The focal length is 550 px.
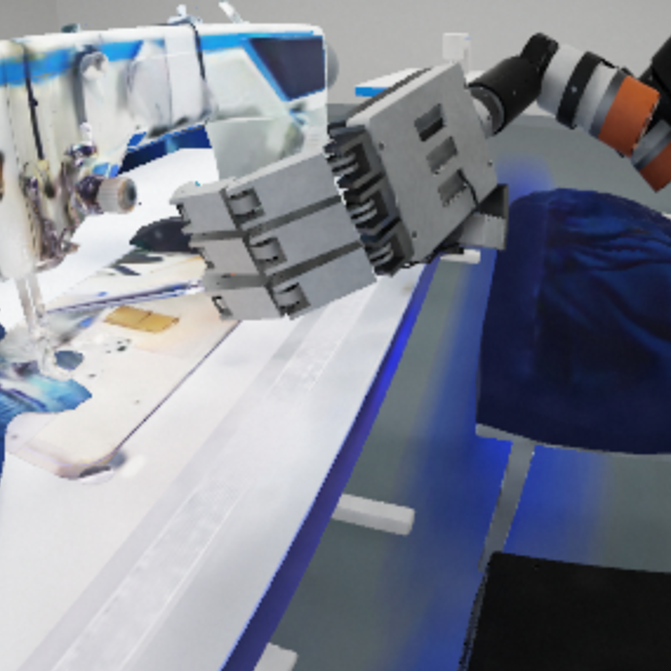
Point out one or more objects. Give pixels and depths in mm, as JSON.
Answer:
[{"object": "white sewing machine", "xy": [12, 142], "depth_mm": 237}]

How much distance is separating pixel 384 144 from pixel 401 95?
39mm

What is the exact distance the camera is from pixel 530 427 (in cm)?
77.0

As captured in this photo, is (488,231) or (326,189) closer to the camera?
(326,189)

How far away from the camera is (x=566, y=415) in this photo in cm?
73.9

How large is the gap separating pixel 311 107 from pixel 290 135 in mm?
62

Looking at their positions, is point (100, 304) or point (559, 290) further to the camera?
point (559, 290)

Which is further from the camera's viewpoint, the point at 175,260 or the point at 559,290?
the point at 559,290

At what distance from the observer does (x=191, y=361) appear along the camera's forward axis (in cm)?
36.0

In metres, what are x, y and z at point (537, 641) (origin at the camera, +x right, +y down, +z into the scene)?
(0.233, 0.348, 0.534)

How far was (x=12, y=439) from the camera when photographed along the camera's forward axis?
0.928 ft

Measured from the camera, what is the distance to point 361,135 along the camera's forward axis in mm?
303

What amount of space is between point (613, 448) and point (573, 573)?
212 mm

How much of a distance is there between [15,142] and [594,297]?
2.654ft

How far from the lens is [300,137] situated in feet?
1.810

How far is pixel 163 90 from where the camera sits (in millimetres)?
331

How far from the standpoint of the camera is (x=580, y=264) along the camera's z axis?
831 mm

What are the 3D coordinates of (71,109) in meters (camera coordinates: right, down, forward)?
(-0.148, -0.127, 0.268)
